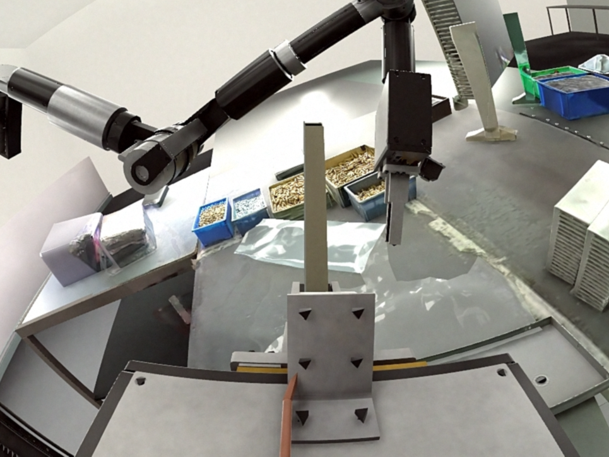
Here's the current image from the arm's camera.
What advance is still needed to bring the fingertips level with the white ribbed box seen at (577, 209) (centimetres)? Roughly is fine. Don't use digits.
Thirteen centimetres

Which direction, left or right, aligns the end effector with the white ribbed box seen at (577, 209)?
Right

